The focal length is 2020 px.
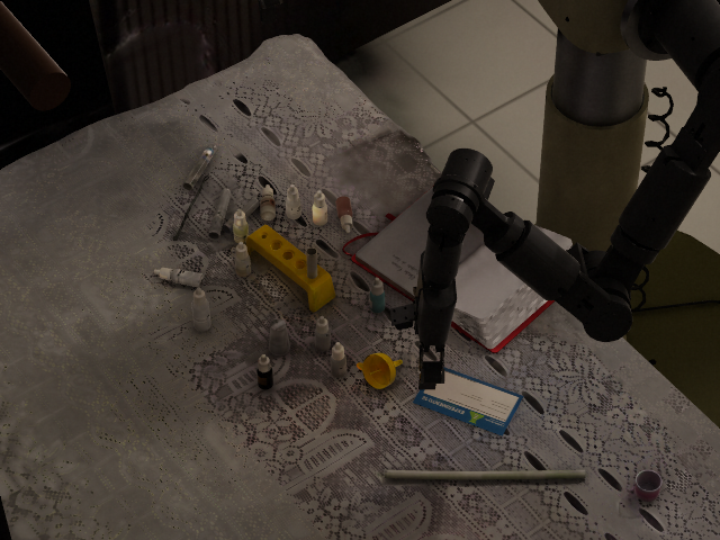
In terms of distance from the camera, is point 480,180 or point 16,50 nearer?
point 16,50

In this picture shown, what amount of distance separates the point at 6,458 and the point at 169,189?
0.564 metres

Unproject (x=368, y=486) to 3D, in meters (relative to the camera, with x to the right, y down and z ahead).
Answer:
(0.012, 0.305, 2.850)

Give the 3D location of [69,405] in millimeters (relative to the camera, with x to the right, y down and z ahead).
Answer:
(-425, 198, 2952)

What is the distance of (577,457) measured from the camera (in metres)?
2.878

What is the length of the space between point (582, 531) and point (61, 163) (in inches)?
41.87

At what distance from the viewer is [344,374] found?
9.765 ft

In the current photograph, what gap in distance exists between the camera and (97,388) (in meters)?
2.972

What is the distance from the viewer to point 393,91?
4.469 m

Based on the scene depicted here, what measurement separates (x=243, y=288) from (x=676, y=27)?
810 mm

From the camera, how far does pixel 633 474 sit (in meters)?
2.858

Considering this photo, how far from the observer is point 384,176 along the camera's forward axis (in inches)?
127.95

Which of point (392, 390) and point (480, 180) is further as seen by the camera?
point (392, 390)

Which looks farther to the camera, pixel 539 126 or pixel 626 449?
pixel 539 126

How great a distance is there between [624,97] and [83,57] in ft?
3.130

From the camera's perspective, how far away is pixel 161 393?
9.727 feet

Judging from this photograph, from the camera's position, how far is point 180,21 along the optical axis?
415.1 centimetres
